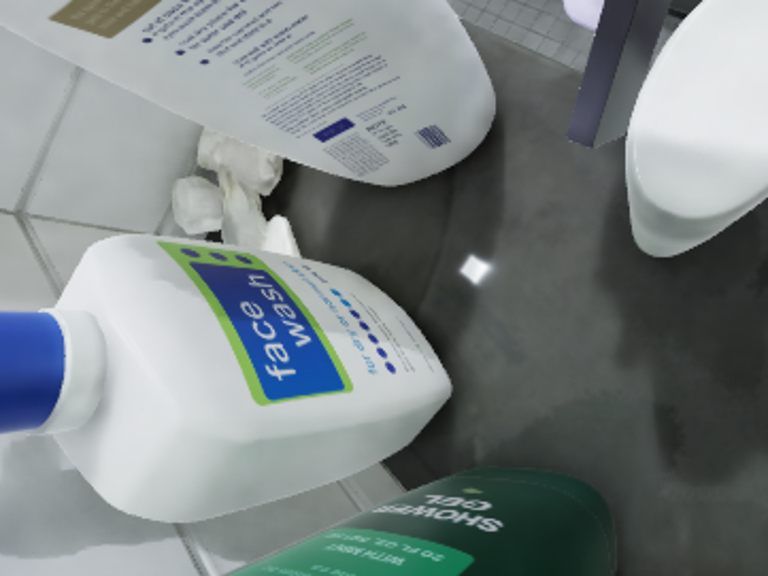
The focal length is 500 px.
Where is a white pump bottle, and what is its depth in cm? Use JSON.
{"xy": [256, 375], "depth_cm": 14.7}
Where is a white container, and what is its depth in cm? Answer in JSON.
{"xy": [705, 134], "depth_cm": 9.1}
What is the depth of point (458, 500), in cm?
15.9
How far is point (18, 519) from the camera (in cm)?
13.8
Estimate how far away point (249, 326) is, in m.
0.160
